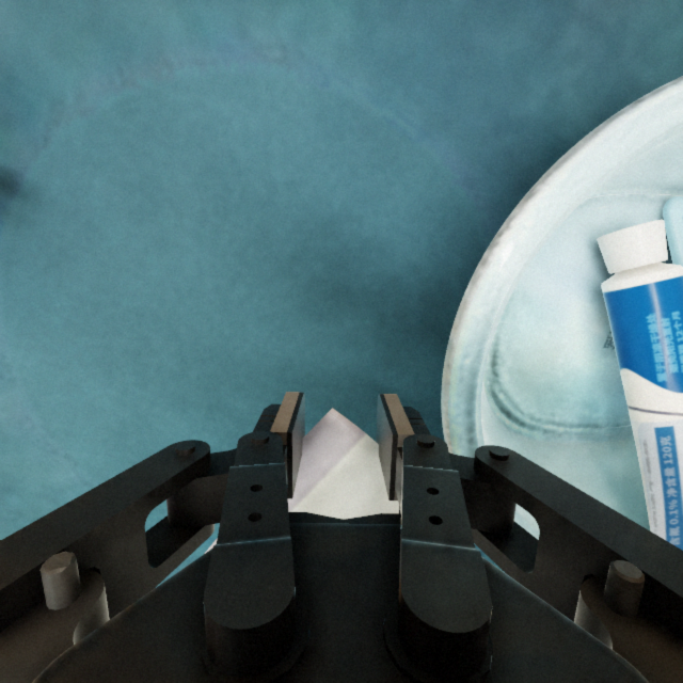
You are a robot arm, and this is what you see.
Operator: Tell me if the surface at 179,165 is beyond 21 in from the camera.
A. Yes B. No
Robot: B
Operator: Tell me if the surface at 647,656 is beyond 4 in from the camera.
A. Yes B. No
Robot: B
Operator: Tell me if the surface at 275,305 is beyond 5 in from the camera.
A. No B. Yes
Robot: B
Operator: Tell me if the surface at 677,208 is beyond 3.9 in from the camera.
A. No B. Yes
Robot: B
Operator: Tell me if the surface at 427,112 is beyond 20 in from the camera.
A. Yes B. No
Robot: B
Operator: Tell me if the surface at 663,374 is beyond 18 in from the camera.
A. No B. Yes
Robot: A
